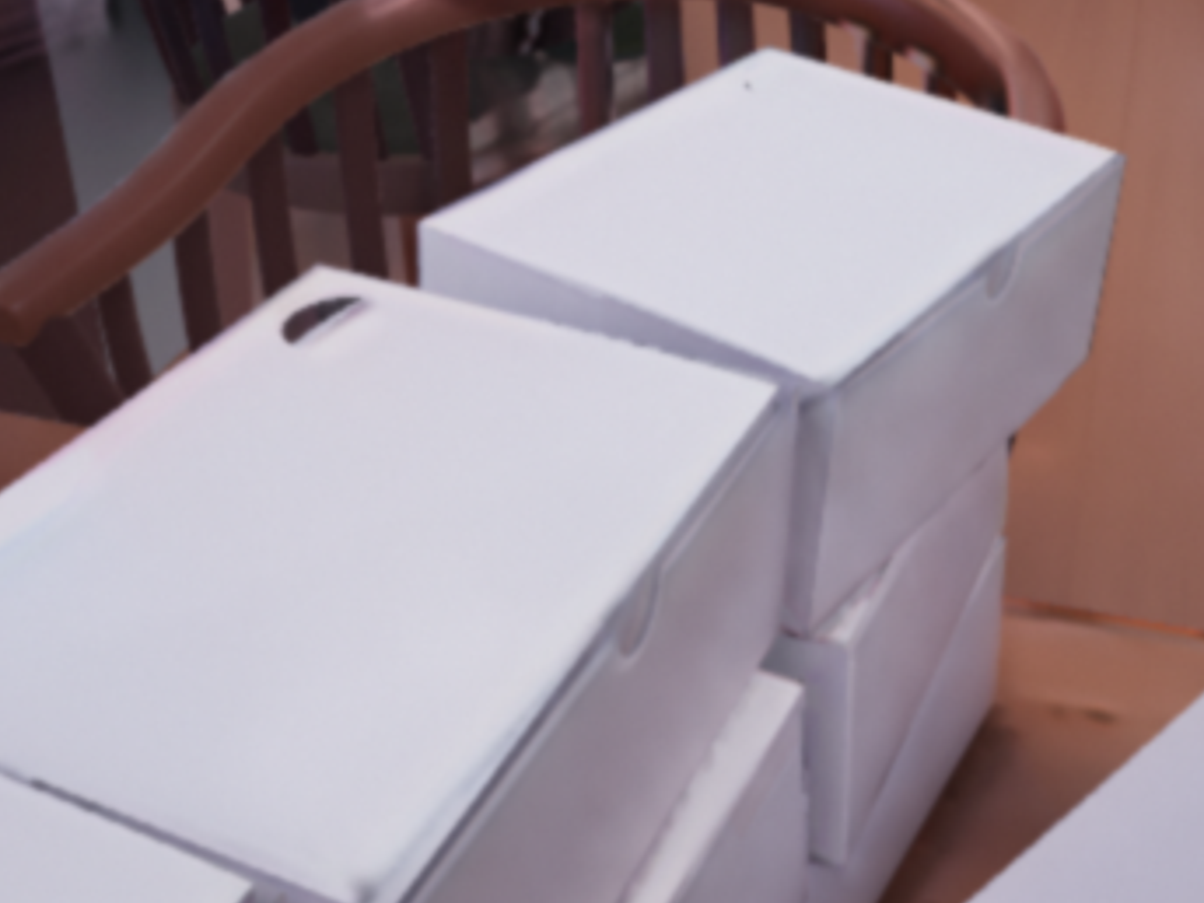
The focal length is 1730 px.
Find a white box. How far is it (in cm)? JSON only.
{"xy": [414, 708], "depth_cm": 28.1}
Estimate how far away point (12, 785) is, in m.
0.258
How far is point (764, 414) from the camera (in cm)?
36.7
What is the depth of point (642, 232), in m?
0.432
